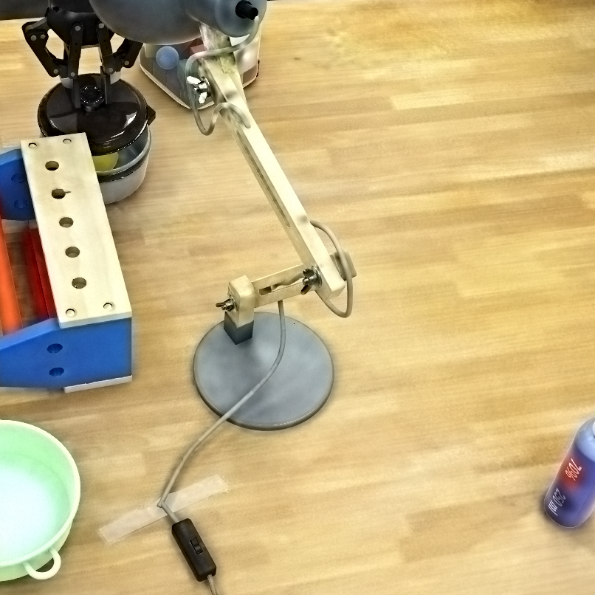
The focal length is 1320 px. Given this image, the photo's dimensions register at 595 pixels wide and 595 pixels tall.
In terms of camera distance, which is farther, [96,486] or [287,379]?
[287,379]

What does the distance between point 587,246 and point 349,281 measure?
492mm

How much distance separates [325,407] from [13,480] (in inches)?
12.85

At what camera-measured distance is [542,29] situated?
179.9 cm

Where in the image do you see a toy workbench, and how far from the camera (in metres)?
(32,177), 1.377 metres

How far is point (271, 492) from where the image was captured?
1.310 m

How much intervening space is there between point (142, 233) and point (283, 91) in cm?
29.7

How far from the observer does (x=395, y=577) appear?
126.5 centimetres

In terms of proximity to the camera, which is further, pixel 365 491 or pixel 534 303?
pixel 534 303

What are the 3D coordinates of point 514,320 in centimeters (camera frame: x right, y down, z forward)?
(24.3, 2.6, 147.7)

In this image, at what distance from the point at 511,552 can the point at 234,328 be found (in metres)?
0.366

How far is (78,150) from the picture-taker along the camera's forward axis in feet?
4.618

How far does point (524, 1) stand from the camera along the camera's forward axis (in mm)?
1833

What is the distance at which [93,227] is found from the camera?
52.90 inches

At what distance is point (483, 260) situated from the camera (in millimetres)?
1528

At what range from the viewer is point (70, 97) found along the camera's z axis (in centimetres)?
148.6

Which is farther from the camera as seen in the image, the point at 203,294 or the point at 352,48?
the point at 352,48

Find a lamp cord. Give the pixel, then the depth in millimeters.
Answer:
(279, 356), 1339 millimeters

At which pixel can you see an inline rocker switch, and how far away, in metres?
(203, 560), 1.238 metres

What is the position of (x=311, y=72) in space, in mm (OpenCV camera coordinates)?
(19, -288, 1699)
